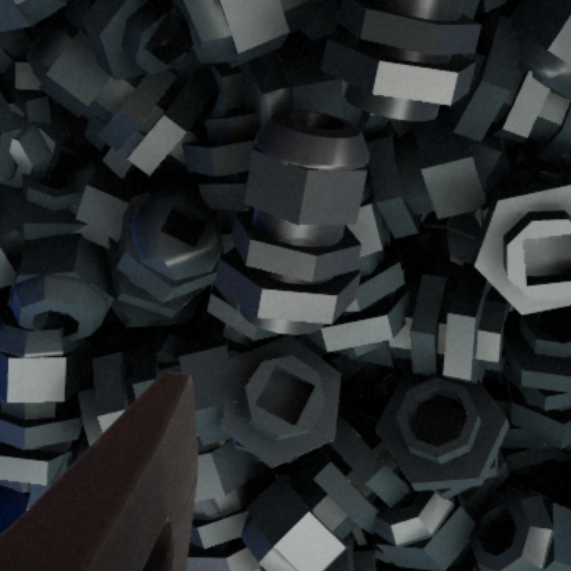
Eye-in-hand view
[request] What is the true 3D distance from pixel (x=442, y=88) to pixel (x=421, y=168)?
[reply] 3 centimetres
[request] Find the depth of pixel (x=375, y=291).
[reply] 19 centimetres
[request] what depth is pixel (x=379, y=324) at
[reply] 19 centimetres
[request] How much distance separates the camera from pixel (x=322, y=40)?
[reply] 19 centimetres
